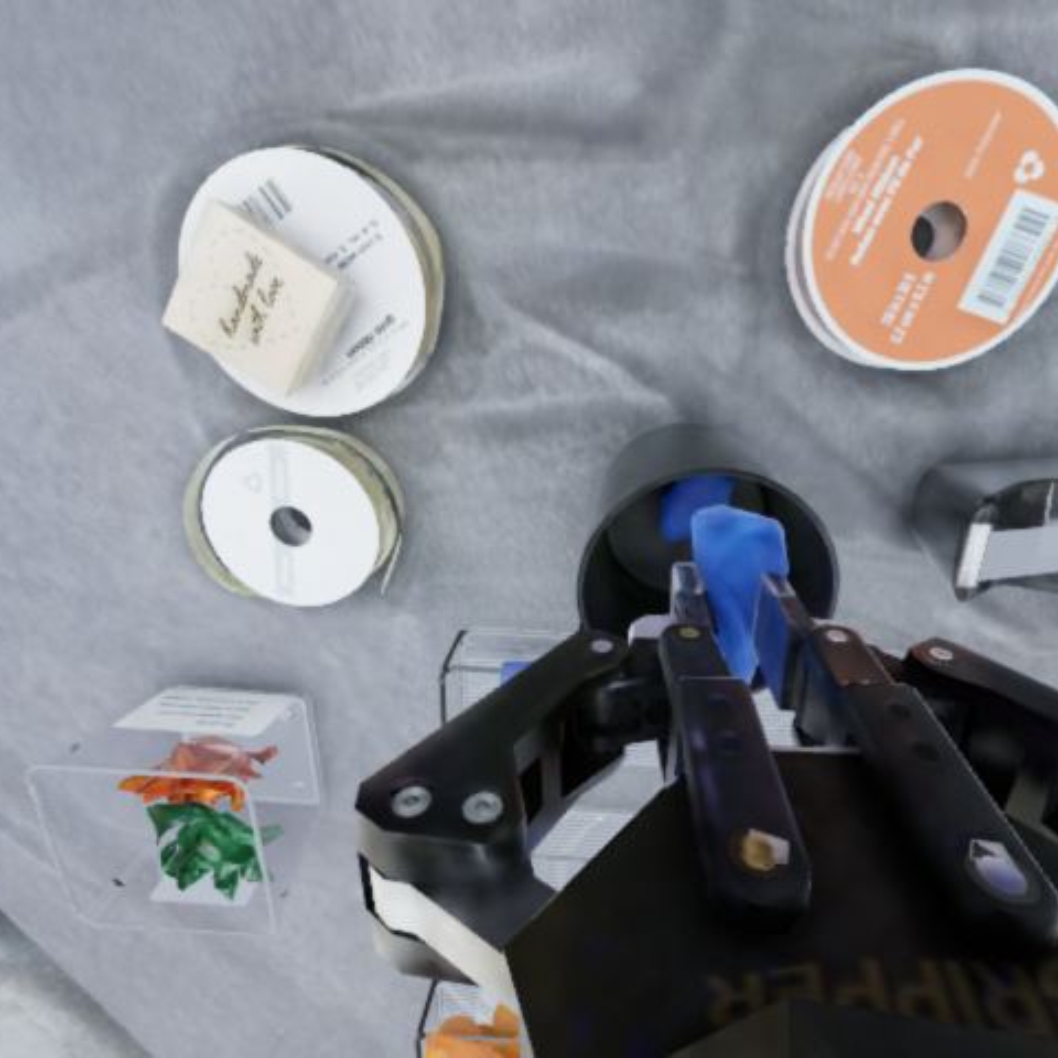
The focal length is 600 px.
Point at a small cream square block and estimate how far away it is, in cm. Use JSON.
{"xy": [252, 305], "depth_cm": 22.0}
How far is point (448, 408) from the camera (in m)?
0.276
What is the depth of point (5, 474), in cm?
29.5
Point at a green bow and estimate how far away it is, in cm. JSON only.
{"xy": [199, 834], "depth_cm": 29.2}
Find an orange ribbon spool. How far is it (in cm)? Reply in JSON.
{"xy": [1006, 146], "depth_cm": 21.0}
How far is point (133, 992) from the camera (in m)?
0.431
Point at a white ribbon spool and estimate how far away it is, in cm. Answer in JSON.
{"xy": [333, 510], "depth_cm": 27.4}
